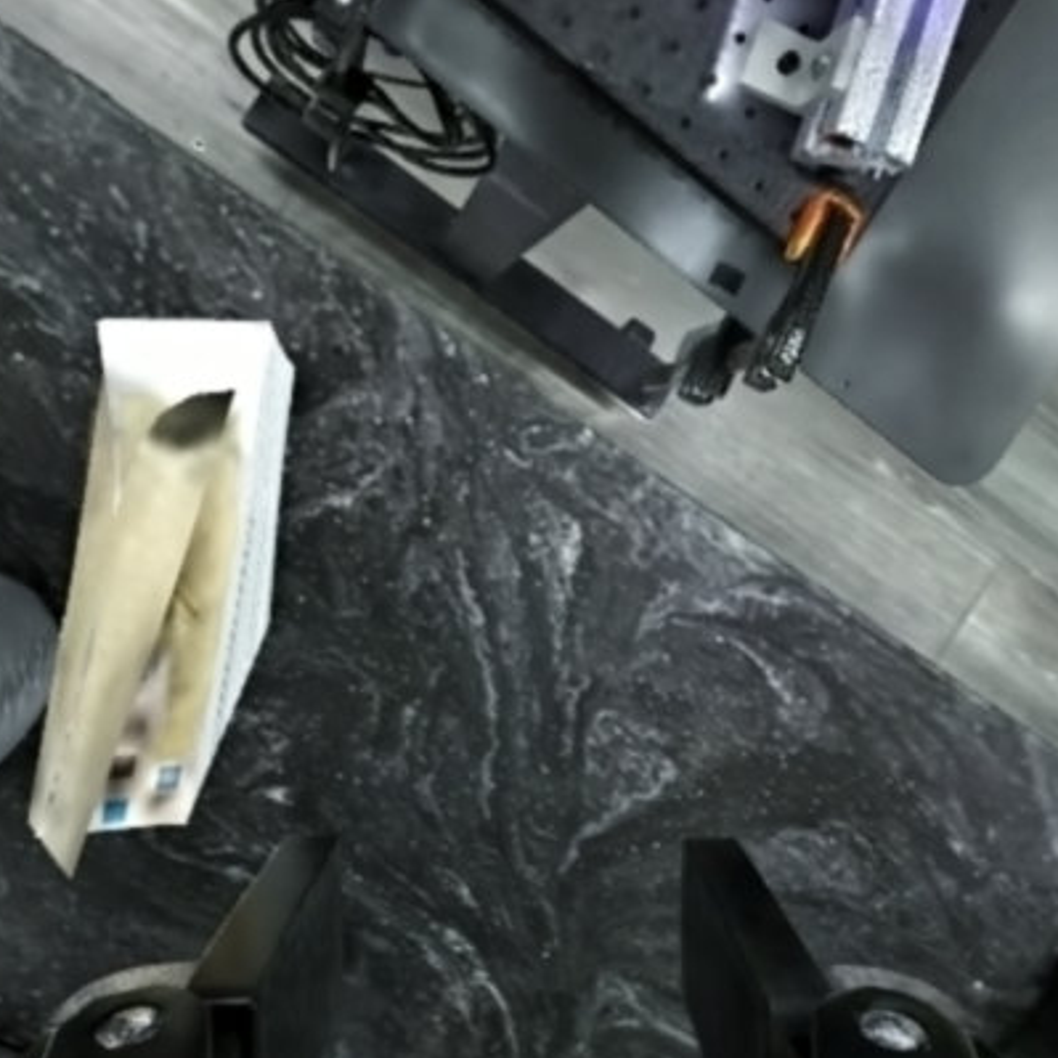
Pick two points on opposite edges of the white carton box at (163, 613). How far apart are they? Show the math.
True size ≈ 9.4 cm
Edges: (133, 827), (205, 321)
Size in pixels = √((205 - 133)² + (827 - 321)²) = 511 px
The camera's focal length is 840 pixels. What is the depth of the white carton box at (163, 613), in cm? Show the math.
Distance = focal length × true size / size in pixels = 840 × 9.4 / 511 = 15.5 cm
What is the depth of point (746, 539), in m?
0.35
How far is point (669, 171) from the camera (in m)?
0.44
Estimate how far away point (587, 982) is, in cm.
36.8
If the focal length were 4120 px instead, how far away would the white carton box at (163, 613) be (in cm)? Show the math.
Distance = focal length × true size / size in pixels = 4120 × 9.4 / 511 = 75.8 cm
